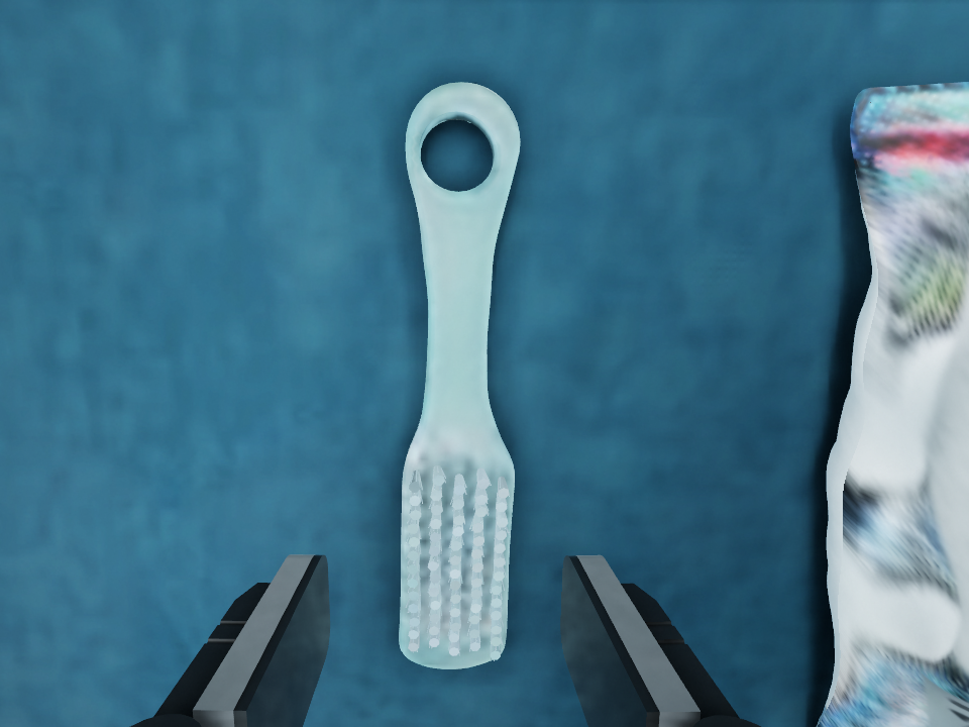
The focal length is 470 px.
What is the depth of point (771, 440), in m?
0.13
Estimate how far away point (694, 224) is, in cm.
12.5
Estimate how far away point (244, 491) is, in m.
0.14
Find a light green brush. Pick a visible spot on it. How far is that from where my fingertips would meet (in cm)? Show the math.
Where the fingertips would meet: pixel (445, 610), depth ≈ 9.1 cm
Light green brush: pixel (457, 596), depth ≈ 12.6 cm
Ahead = object depth - fingertip depth = 12.6 - 9.1 = 3.5 cm
Right of the fingertips ≈ 0.3 cm
Down from the fingertips ≈ 1.5 cm
Total distance = √(ahead² + right² + down²) = √(3.5² + 0.3² + 1.5²) = 3.8 cm
